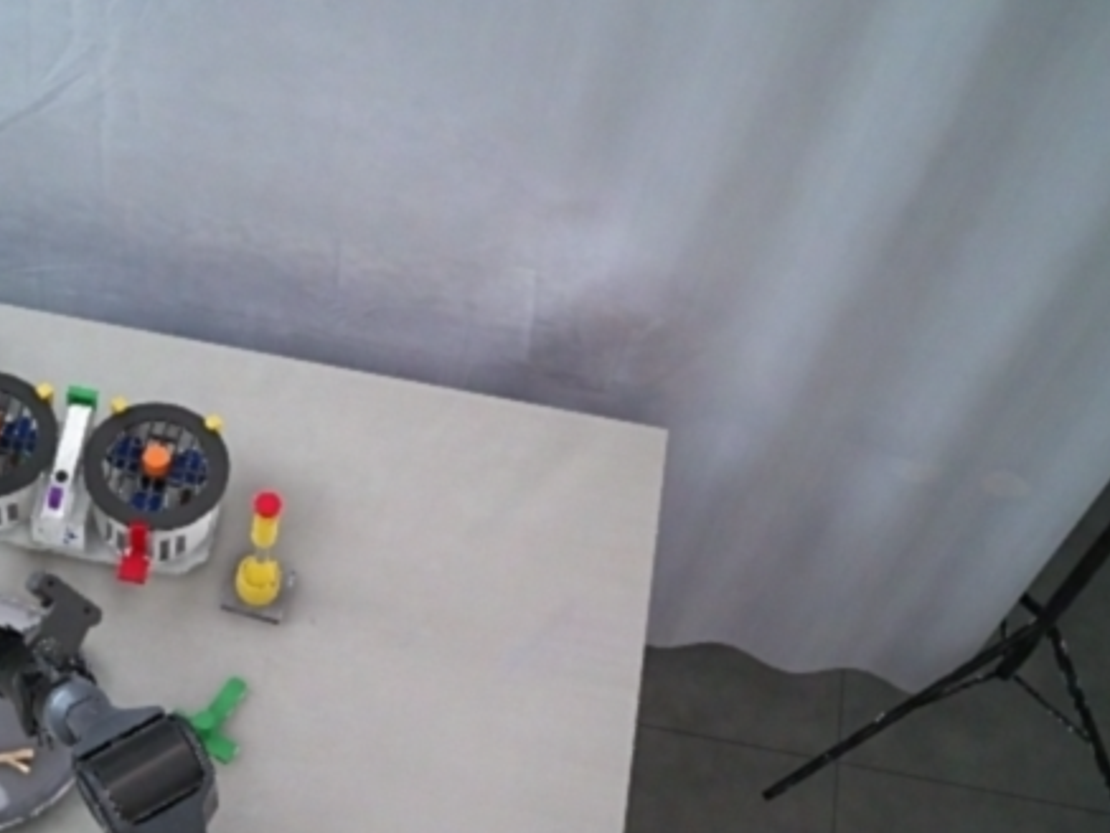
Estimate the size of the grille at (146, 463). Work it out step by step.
True size ≈ 14.8 cm
Endpoints: (84, 451), (228, 480)
Size in pixels = sqrt((228 - 84)^2 + (480 - 451)^2) = 147 px
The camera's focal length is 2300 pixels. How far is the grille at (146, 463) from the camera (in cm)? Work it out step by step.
Distance from the camera = focal length * true size / size in pixels = 2300 * 14.8 / 147 = 231.6 cm
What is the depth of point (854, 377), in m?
2.513
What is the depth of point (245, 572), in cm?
234.4
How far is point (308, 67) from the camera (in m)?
2.217
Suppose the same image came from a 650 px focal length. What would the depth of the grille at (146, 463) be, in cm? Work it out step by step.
Distance from the camera = focal length * true size / size in pixels = 650 * 14.8 / 147 = 65.4 cm
